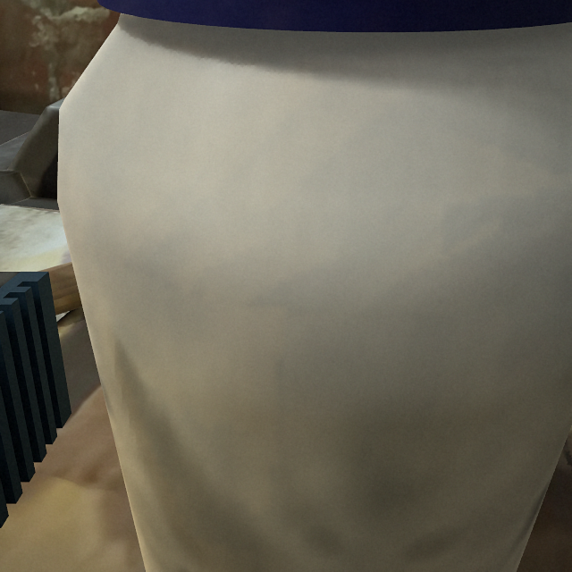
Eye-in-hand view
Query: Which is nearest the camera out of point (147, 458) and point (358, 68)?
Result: Point (358, 68).
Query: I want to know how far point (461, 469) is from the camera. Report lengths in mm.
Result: 85 millimetres.
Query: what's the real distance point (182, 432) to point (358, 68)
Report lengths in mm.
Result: 58 millimetres.
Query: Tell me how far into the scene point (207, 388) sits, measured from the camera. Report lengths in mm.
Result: 80 millimetres.
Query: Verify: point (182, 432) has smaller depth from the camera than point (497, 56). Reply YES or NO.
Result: NO.
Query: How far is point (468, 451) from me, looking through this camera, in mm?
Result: 83 millimetres.
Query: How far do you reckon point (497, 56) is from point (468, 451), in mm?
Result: 54 millimetres.
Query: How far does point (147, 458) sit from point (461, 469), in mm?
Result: 53 millimetres.
